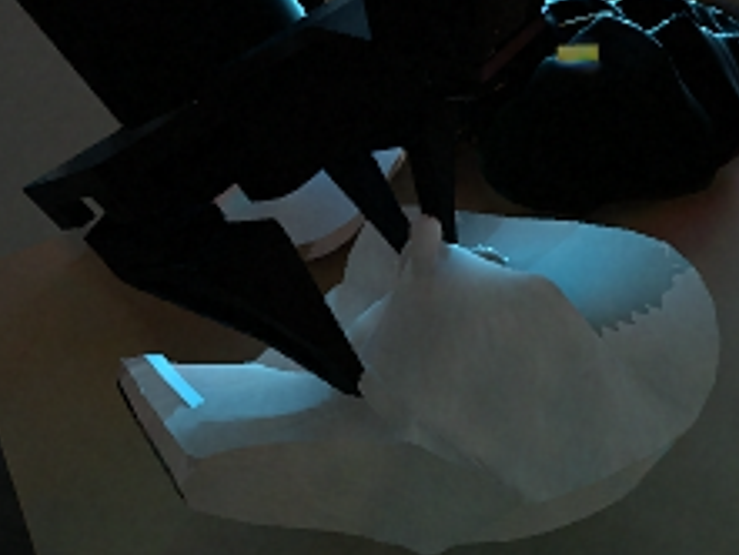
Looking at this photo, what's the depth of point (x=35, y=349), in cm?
53.8

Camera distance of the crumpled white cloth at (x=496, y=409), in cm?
17.2

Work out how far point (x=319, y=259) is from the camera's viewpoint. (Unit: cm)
56.1

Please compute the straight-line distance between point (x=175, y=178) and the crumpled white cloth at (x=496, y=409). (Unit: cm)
11.5

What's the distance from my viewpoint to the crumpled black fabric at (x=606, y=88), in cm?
50.6

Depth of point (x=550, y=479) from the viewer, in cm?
16.1

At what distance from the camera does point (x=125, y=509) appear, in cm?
43.0

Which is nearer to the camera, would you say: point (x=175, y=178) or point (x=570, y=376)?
point (x=570, y=376)

